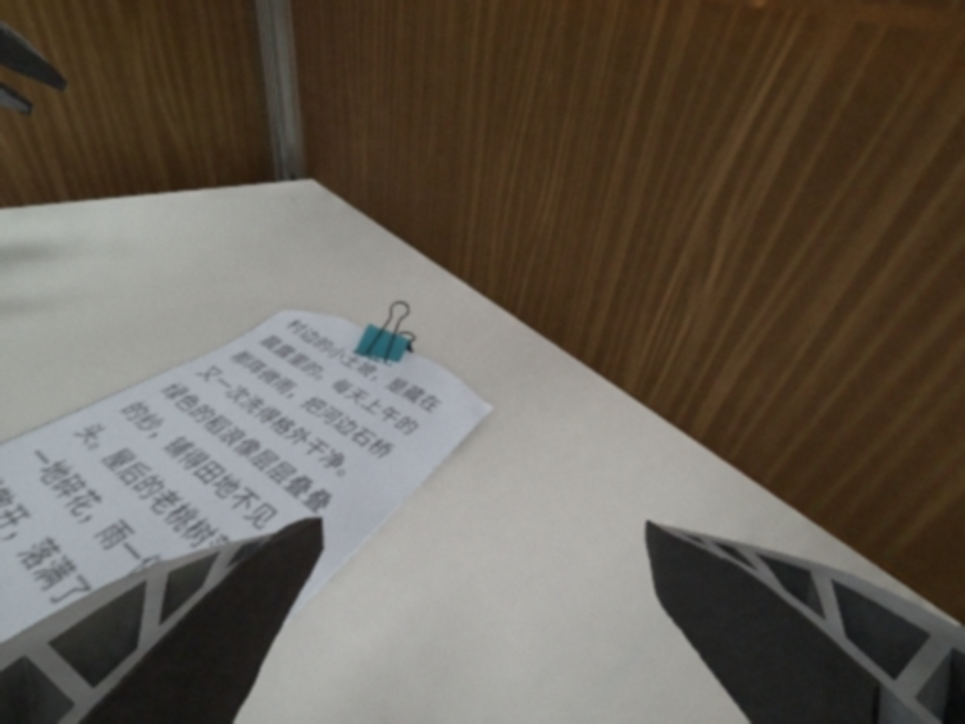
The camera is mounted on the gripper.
Whether the point at (368, 398) is to the gripper's right. no
Is the teal binder clip on the gripper's line, within 2 in? no
Please give the three-axis offset from the jaws to the point at (253, 378). 6.6 in left; 0.3 in up; 9.9 in forward
How far do I need to slide sideways to line up with the point at (144, 530)? 7.0 in left
How far does the hand have to reach forward to get level with the point at (144, 530)? 5.5 in
how far do I still have to push forward to be even with the teal binder clip 11.5 in
How far to go forward till I'm level with the point at (368, 398)? 9.6 in
